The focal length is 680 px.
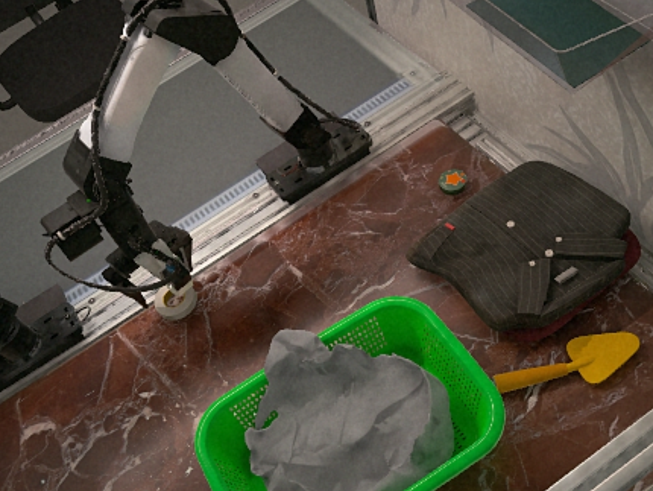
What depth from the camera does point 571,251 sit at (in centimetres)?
98.8

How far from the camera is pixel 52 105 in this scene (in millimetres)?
2086

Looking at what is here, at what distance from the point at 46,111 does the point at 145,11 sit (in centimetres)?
136.5

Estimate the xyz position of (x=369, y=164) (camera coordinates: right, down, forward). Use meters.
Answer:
(0.079, -0.147, 1.261)

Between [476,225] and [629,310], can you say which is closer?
[629,310]

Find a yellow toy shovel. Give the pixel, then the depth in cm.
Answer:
[614, 347], 94.2 cm

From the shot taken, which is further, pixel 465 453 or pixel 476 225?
pixel 476 225

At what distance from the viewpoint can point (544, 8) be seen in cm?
86.5

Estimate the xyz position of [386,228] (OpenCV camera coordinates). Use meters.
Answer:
(0.102, -0.028, 1.168)

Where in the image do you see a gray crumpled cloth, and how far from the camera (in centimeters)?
(318,478), 89.5 centimeters

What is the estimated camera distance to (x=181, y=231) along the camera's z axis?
1101 mm

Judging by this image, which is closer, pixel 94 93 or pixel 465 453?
pixel 465 453

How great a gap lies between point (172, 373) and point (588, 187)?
2.353 feet

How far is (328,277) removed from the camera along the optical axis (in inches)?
44.76

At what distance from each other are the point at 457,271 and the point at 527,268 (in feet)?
0.333

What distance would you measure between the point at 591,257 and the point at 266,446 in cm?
53.6

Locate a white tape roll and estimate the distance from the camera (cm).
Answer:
(172, 315), 114.8 cm

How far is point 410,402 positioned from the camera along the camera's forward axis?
0.913m

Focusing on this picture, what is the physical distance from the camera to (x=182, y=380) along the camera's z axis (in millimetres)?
1086

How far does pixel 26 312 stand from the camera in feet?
4.011

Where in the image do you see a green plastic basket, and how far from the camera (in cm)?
(231, 456), 95.6 cm
